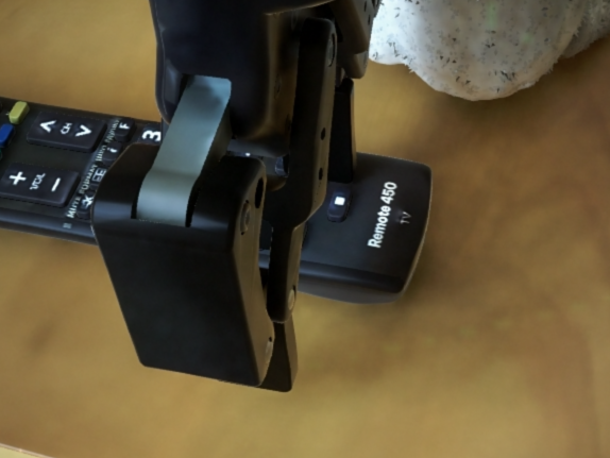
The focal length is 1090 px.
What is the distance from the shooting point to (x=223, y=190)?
0.190m

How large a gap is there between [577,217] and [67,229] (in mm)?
159

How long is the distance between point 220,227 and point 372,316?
0.484ft

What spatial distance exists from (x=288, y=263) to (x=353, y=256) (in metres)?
0.074

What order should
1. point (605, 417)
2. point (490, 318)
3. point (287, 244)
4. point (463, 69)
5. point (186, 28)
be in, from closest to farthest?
1. point (186, 28)
2. point (287, 244)
3. point (605, 417)
4. point (490, 318)
5. point (463, 69)

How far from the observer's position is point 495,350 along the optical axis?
1.045 ft

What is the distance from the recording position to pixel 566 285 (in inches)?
13.08

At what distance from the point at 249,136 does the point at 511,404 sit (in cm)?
13.6

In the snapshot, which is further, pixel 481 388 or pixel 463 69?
pixel 463 69

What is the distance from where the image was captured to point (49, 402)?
0.314 metres

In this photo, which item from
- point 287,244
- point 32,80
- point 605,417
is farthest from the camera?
point 32,80

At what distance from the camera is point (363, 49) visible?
27.3cm

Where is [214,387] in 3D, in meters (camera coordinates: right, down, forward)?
(-0.026, 0.046, 0.315)

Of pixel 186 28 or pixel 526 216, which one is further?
pixel 526 216

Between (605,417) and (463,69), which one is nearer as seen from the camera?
(605,417)

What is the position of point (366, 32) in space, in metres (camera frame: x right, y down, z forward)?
(0.015, -0.048, 0.265)

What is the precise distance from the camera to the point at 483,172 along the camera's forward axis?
36.3 cm

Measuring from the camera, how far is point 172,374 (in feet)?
1.044

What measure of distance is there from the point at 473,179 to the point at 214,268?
18.4 cm

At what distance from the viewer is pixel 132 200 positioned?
190mm

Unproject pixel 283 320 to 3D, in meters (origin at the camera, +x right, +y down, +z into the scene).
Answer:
(-0.005, 0.020, 0.246)

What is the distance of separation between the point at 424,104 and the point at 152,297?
19.9cm

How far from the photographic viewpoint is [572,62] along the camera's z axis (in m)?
0.395
